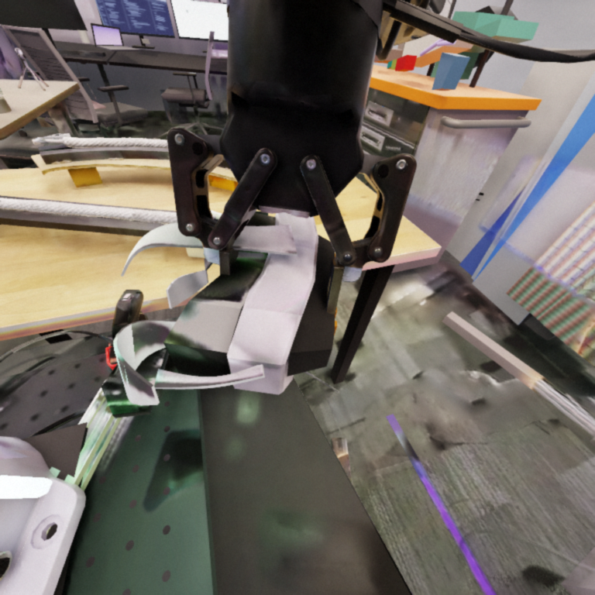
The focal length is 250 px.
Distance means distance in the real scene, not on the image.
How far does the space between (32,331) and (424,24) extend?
0.527m

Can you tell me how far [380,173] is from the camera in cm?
13.6

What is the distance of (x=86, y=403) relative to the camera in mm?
256

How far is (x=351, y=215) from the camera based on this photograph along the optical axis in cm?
61.1

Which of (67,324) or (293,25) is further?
(67,324)

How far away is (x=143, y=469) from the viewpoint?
21.9cm

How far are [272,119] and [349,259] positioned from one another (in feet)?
0.288

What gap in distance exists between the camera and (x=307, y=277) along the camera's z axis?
0.171 m

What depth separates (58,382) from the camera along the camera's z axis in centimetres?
27.0

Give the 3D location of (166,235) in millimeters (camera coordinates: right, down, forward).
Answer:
(-103, -48, 196)

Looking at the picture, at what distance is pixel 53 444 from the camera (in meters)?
0.202

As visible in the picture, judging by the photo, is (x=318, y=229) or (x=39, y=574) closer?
(x=39, y=574)

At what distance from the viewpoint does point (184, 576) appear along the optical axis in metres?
0.177

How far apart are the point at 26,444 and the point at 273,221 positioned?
270mm

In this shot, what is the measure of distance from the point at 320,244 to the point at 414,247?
1.262 feet

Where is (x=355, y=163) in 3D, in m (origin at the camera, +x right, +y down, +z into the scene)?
(0.032, -0.074, 0.139)

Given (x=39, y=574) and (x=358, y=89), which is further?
(x=39, y=574)
